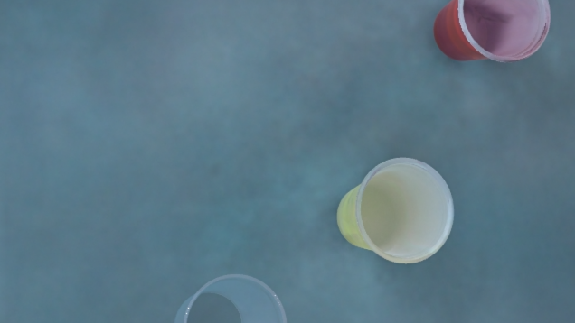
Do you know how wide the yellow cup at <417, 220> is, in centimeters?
I'd say 8 cm.
